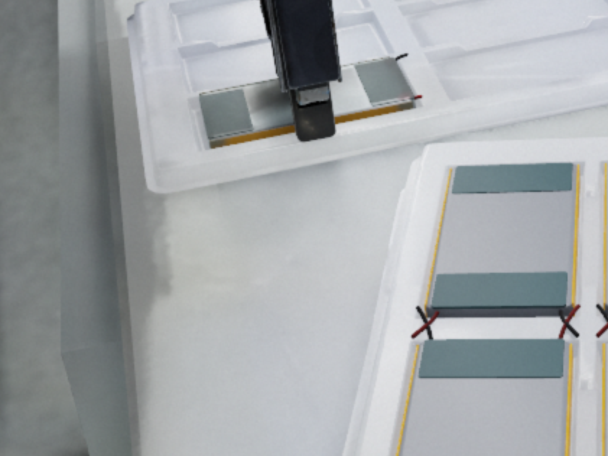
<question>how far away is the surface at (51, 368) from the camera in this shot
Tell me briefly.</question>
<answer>It's roughly 196.6 centimeters from the lens.</answer>
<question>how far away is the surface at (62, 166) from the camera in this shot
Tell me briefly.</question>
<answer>It's roughly 118.5 centimeters from the lens.</answer>
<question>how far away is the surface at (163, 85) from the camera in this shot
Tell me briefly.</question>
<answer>It's roughly 88.6 centimeters from the lens.</answer>
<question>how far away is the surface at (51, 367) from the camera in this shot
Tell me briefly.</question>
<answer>It's roughly 196.9 centimeters from the lens.</answer>
